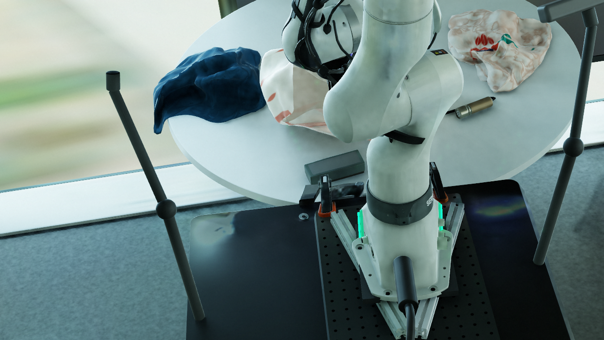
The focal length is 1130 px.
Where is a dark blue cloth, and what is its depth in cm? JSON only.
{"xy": [220, 72], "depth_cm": 264.1}
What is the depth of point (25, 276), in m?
3.424
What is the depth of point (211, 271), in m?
2.163
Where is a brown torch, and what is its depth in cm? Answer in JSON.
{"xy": [486, 100], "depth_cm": 257.2}
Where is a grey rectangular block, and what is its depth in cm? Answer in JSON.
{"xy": [340, 168], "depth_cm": 242.0}
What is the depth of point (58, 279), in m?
3.398
